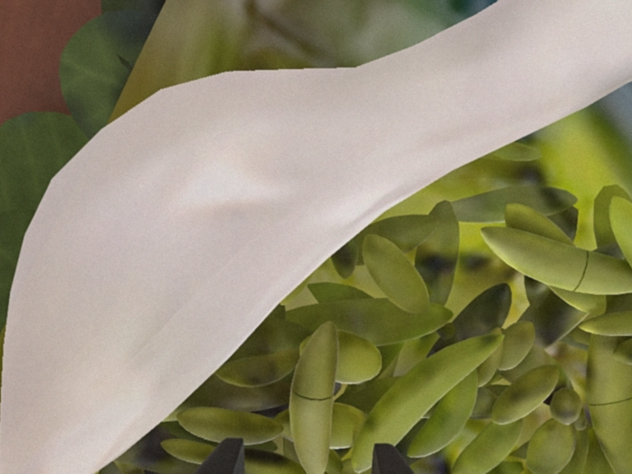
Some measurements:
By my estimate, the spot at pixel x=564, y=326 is 0.155 m from the camera.
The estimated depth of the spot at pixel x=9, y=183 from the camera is 0.192 m.
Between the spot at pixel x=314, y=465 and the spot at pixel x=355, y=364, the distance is 0.021 m.
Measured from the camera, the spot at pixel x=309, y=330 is 0.144 m away.
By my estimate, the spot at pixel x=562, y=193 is 0.146 m from the camera.
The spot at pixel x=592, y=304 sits 0.147 m from the camera.
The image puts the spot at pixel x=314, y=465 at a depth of 0.136 m.
